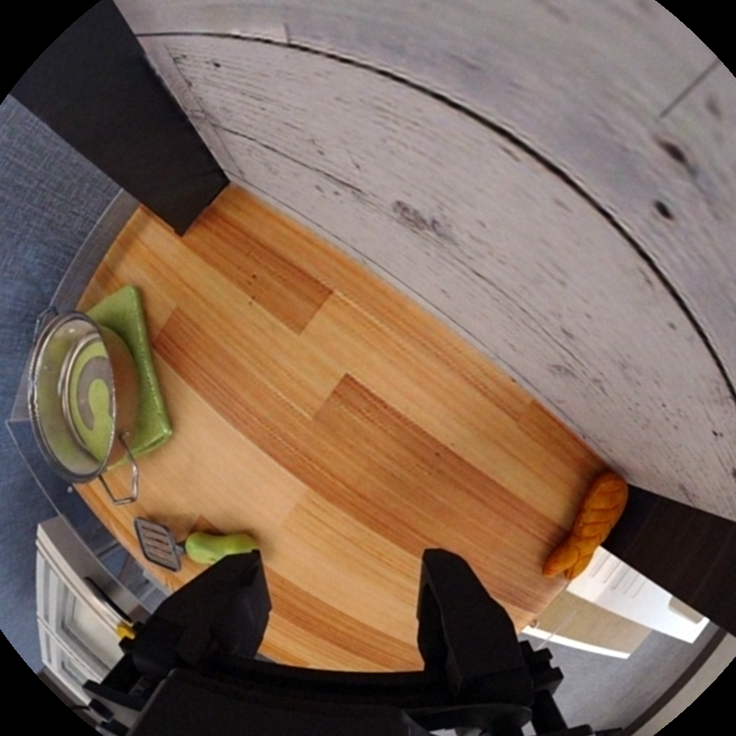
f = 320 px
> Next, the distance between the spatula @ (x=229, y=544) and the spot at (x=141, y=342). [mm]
The distance of the spatula @ (x=229, y=544) from the spot at (x=141, y=342) is about 125 mm.
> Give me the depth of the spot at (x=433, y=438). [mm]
The range from the camera to the spot at (x=433, y=438) is 157 mm.
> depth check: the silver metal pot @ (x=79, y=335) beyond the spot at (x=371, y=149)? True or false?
True
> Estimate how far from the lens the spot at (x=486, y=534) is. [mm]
In this image, the depth of the spot at (x=486, y=534) is roughly 154 mm.
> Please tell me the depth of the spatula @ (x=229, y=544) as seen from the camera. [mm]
From the viewpoint of this photo, the spatula @ (x=229, y=544) is 140 mm away.
